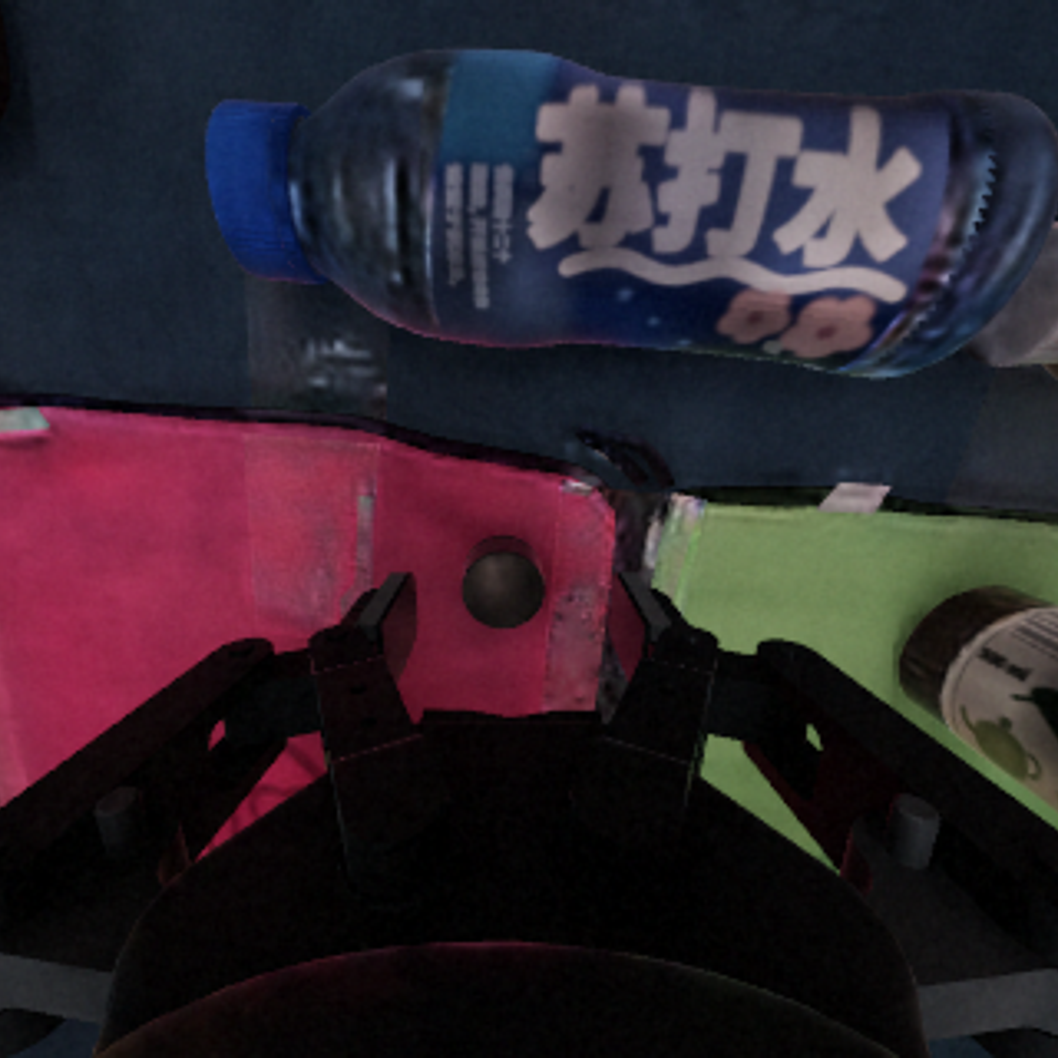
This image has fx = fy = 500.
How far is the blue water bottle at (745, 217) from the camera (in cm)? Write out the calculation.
Actual span ≈ 18.0 cm
Endpoints: (287, 180), (1044, 242)
Span in pixels = √((1044 − 287)² + (242 − 180)²) = 760 px
Depth = focal length × actual span / span in pixels = 500 × 18.0 / 760 = 11.8 cm
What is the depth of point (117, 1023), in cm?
4.5
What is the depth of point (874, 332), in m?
0.133
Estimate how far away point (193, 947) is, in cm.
5.0
